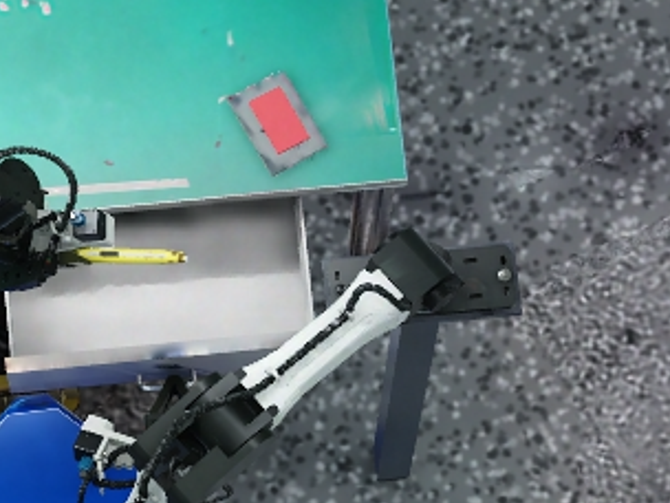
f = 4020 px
Q1. Which is nearer in depth, the point at 375,78 or the point at 426,80?
A1. The point at 375,78

Q2. Which is further into the scene, the point at 289,195 or the point at 565,144?
A2. The point at 565,144

Q3. Estimate depth: the point at 14,420.
A3. 4.6 m

Q4. Range to the point at 245,332?
A4. 4.5 m

Q5. The point at 104,133 — depth?
A5. 4.4 m

